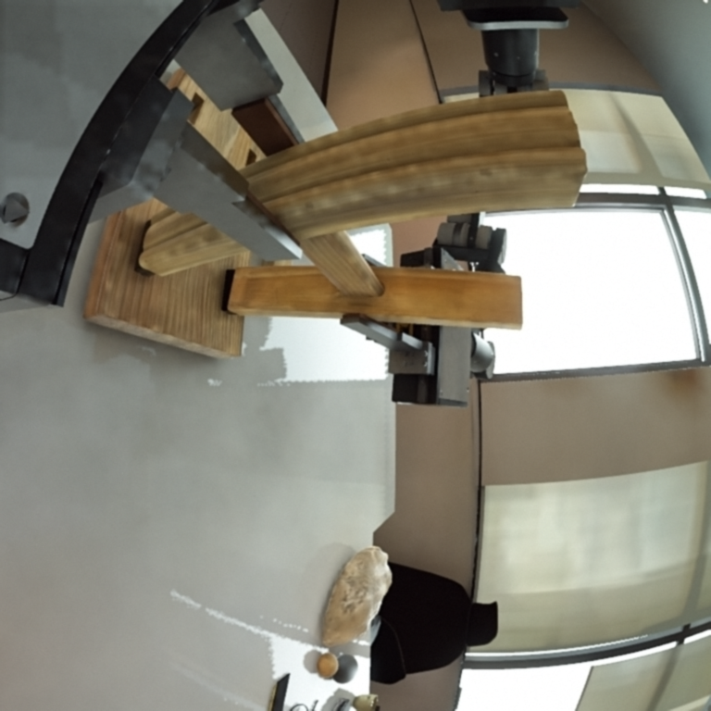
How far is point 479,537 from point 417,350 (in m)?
1.567

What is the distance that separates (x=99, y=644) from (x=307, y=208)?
276 mm

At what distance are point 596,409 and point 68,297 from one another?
1.798 meters

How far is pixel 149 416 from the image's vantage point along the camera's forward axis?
0.683ft

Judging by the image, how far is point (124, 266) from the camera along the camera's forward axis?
0.167m

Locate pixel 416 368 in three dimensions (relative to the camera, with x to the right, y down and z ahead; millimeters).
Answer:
(49, 11, 279)

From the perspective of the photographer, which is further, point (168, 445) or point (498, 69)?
point (498, 69)

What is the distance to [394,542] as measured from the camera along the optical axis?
157.4 cm

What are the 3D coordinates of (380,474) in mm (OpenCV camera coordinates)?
(53, 258, 723)

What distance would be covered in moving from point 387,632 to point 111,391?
1.377m

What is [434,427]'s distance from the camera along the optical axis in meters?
1.629

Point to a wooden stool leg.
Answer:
[498,298]

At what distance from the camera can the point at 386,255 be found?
2.945 ft

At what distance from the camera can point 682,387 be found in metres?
1.192

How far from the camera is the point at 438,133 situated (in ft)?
0.281

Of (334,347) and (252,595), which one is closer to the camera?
(252,595)

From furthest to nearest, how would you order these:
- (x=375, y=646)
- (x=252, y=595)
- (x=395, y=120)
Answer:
(x=375, y=646) → (x=252, y=595) → (x=395, y=120)

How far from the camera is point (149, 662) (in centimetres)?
15.1
